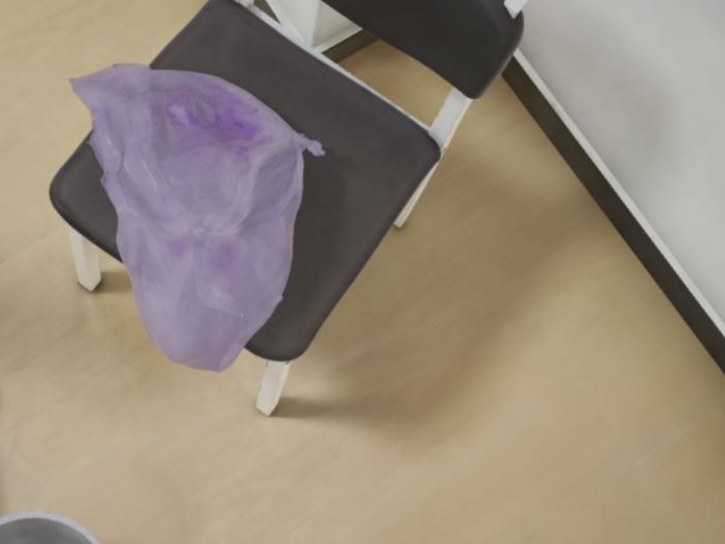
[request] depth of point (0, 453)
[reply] 2.37 m or so.
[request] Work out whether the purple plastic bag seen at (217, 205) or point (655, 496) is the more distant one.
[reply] Point (655, 496), by depth.
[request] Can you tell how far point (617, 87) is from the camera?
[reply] Looks like 2.30 m.
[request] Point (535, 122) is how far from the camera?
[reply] 2.60 m or so.
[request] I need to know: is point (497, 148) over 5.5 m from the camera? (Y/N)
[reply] N.
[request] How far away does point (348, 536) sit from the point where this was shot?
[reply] Close to 2.39 m.
